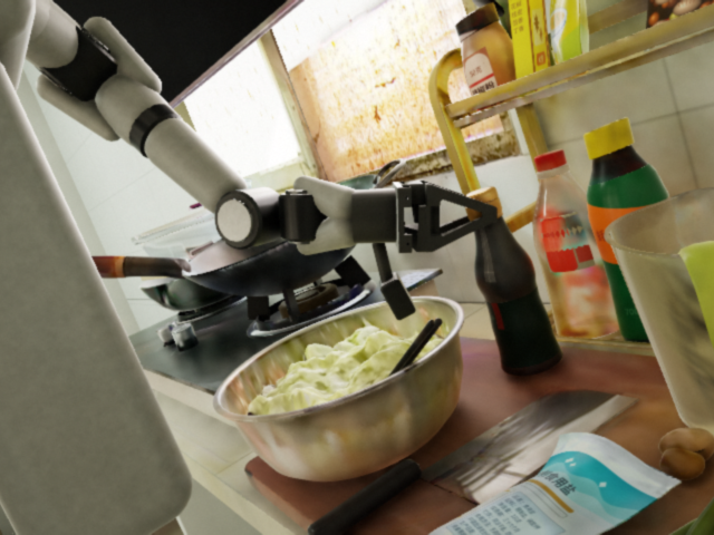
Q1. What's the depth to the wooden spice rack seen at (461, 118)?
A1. 72 cm

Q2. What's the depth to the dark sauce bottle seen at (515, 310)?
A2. 65 cm

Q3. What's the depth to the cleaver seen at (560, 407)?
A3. 58 cm

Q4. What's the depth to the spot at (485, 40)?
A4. 67 cm

